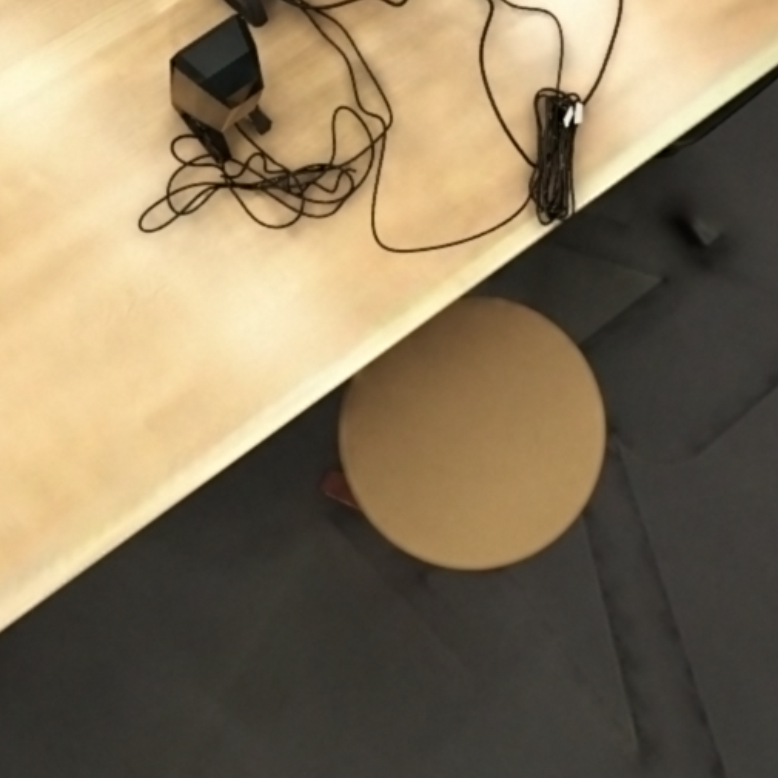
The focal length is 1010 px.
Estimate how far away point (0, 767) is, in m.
1.676
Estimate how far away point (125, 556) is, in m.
1.751
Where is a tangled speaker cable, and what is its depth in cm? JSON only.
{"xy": [576, 117], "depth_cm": 92.4}
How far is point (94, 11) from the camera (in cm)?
88.7
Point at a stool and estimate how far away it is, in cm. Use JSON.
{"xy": [482, 492], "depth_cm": 122.1}
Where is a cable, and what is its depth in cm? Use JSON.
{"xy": [225, 176], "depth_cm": 85.9}
